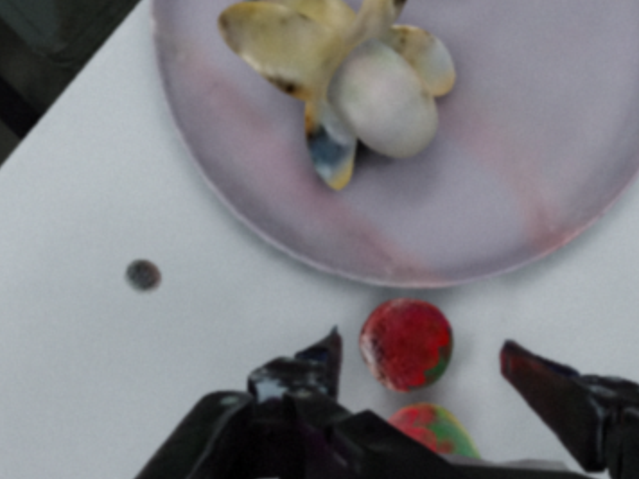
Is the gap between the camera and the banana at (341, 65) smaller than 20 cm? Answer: Yes.
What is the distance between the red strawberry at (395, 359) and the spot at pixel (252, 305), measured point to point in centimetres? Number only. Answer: 8.8
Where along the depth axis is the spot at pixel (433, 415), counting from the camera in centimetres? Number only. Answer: 16.9
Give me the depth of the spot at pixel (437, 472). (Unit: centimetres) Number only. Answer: 5.9
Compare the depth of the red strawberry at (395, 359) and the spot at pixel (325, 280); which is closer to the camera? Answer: red strawberry at (395, 359)
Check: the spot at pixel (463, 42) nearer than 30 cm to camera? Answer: Yes.
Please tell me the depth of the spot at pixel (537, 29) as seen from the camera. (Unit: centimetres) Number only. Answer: 18.0
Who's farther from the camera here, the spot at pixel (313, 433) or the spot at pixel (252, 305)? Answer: spot at pixel (252, 305)
